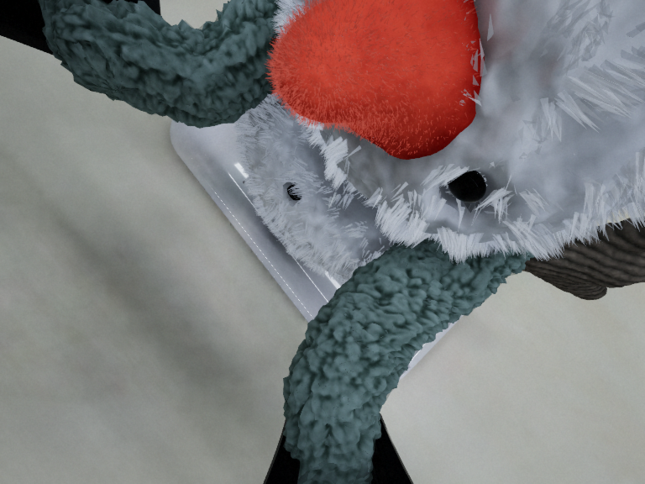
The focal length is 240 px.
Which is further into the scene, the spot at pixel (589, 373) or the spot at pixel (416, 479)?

It's the spot at pixel (589, 373).

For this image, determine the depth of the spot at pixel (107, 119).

Estimated at 18.7 cm.

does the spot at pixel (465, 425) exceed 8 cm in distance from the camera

Yes

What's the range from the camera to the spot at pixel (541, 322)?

I'd say 21.7 cm.

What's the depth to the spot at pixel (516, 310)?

About 21.5 cm.

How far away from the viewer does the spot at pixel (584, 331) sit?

It's about 22.3 cm away.

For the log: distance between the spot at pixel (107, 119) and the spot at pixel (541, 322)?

Looks like 39.8 cm.

